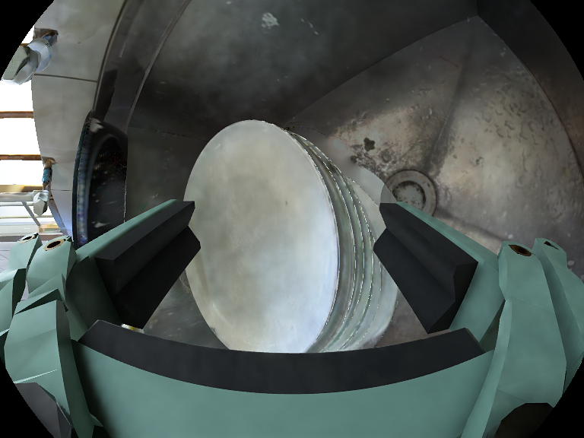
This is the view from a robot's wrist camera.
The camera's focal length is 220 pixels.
**Question:** My fingers vs the point at (356, 331): how far apart, left to right? Reply in plain English.
**Answer:** 6.5 cm right, roughly.

**Question:** Is the point at (312, 171) within 1 cm of the gripper's line of approach?
**Answer:** no

**Question:** Would the hand remain short of the point at (356, 331) following a 2 cm forward move along its axis?
**Answer:** yes

